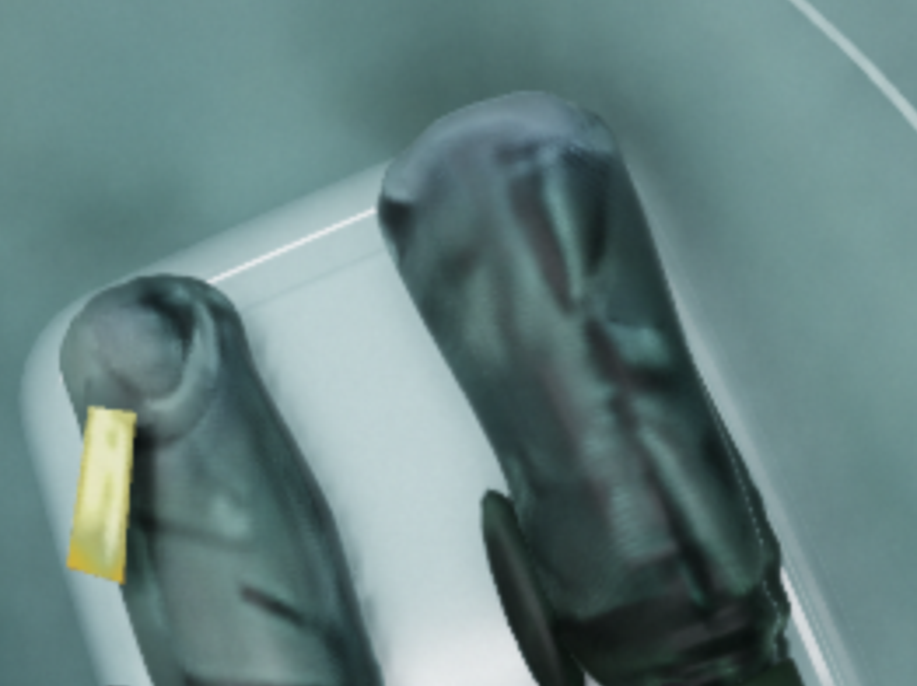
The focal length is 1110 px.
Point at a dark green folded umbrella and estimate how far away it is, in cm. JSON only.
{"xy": [519, 327], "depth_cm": 23.9}
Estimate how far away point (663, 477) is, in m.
0.227
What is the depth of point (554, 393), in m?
0.234
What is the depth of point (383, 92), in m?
0.268
